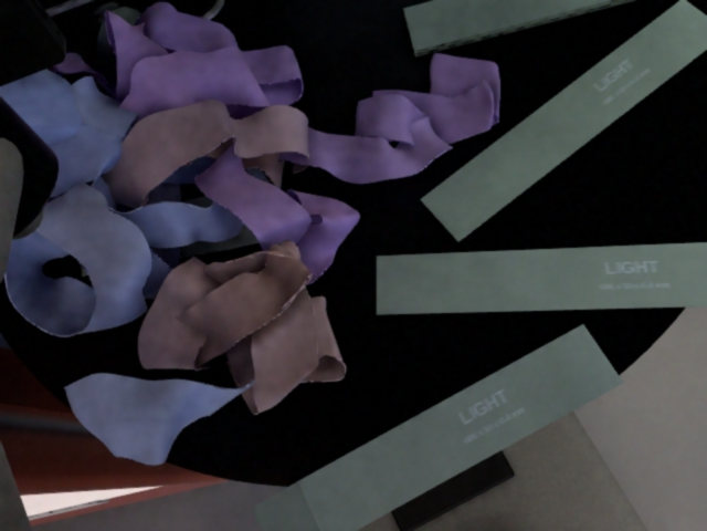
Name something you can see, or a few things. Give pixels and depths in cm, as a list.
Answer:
- purple band (453, 117): 48.4 cm
- blue band (137, 428): 35.4 cm
- pale green band (463, 202): 46.9 cm
- pink band (179, 128): 42.6 cm

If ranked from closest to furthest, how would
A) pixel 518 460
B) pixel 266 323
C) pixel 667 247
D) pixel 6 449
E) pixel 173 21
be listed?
pixel 266 323 → pixel 667 247 → pixel 173 21 → pixel 6 449 → pixel 518 460

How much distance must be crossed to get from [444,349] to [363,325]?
0.067m

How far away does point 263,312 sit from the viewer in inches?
15.48

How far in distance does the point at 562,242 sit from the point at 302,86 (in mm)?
266

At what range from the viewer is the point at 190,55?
434 millimetres

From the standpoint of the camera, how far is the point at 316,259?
45.5cm

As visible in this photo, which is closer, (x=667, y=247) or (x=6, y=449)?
(x=667, y=247)

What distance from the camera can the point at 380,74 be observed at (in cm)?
52.2

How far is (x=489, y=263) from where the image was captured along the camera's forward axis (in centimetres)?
45.0

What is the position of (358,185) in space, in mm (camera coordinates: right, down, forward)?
(4, -71, 492)

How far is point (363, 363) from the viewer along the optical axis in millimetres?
444

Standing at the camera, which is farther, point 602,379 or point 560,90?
point 560,90

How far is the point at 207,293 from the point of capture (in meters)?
0.425

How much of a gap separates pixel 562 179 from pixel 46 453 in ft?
1.999

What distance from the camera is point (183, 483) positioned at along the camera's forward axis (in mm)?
927

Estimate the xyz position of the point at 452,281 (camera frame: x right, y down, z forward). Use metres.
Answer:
(0.080, 0.013, 0.450)

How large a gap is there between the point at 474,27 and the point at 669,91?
0.579 ft
